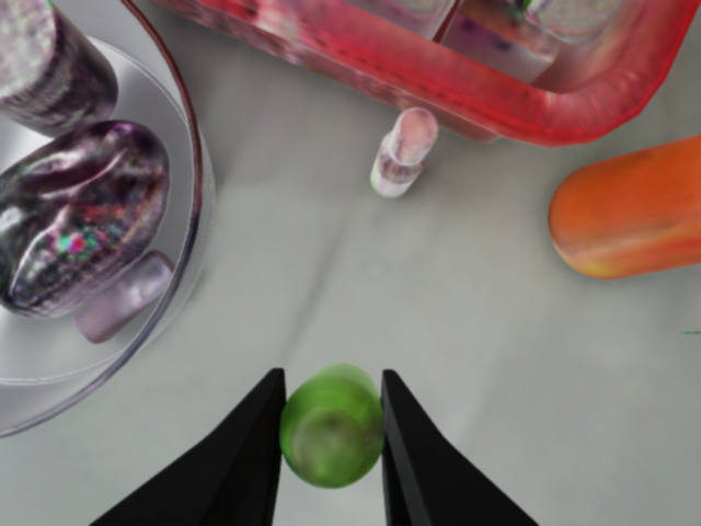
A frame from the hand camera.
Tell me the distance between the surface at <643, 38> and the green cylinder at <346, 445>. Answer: 15.9 centimetres
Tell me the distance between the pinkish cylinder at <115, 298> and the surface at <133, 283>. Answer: 1.0 centimetres
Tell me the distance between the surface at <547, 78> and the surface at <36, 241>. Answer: 22.8 centimetres
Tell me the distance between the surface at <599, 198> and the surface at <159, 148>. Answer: 19.3 centimetres
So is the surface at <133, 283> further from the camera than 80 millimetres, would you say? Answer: yep
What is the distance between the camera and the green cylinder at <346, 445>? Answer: 9.6 centimetres
